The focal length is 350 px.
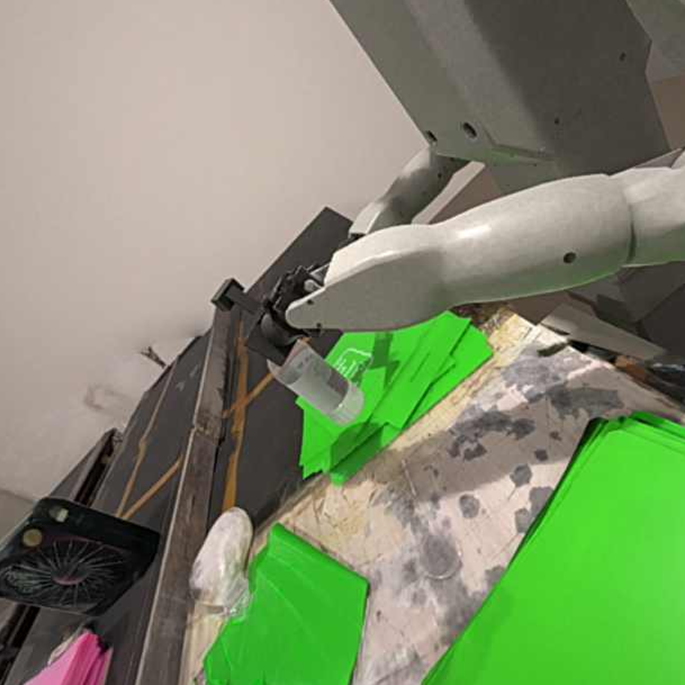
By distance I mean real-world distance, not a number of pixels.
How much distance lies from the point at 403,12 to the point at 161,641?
117.2cm

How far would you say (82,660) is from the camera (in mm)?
989

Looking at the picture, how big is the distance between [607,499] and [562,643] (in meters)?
0.15

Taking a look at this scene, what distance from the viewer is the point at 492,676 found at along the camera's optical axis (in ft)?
1.27

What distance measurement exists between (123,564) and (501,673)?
1.25 meters

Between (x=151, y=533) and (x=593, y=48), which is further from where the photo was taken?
(x=151, y=533)

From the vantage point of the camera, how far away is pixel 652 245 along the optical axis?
30.9cm

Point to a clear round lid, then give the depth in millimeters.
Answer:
(440, 553), 537 millimeters

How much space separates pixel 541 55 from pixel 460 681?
2.440ft

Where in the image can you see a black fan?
[75,573]

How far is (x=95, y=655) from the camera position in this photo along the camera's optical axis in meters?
1.02

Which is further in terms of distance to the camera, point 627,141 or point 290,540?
point 290,540

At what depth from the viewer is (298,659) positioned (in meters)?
0.57

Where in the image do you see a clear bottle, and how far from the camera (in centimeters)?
[332, 397], 64.6 centimeters

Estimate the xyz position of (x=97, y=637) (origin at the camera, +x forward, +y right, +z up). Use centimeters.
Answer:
(106.1, -73.3, -87.7)

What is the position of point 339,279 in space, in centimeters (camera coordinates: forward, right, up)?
(36.1, -0.4, 6.5)

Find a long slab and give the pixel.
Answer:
(155, 681)

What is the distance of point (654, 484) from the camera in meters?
0.39

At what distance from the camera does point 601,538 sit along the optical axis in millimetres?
392

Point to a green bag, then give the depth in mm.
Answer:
[400, 411], 758 mm

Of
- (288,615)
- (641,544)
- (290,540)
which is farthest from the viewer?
(290,540)

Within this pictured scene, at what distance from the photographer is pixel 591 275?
329 mm
